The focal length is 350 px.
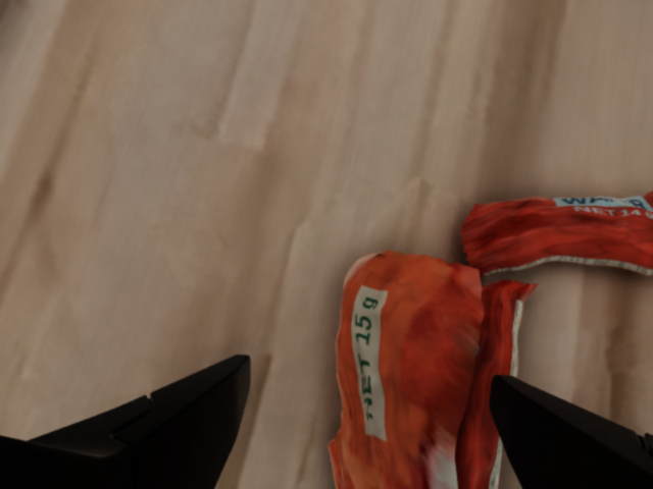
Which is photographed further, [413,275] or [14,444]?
[413,275]

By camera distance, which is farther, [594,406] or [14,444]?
[594,406]

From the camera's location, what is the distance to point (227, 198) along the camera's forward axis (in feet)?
0.493

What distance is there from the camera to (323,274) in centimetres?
14.3

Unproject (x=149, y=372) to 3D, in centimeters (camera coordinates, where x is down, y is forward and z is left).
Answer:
(5.0, 13.7, 6.9)

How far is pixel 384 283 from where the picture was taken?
0.358 ft

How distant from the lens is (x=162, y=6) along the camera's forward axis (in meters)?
0.170

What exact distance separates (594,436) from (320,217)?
108 mm

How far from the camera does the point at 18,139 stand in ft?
0.519

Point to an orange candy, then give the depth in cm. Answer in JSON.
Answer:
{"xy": [404, 360], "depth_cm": 9.9}

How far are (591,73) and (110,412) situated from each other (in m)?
0.209

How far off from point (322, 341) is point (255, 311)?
29 mm

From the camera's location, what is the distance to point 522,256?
0.129 m

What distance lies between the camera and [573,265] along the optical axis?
0.141 meters

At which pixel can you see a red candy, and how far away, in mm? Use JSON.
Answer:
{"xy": [580, 231], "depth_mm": 124}

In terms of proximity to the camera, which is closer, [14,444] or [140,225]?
[14,444]

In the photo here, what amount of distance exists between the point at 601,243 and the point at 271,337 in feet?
0.410

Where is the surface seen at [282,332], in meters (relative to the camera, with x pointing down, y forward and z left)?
(0.035, 0.139, 0.017)

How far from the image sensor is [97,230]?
0.149 metres
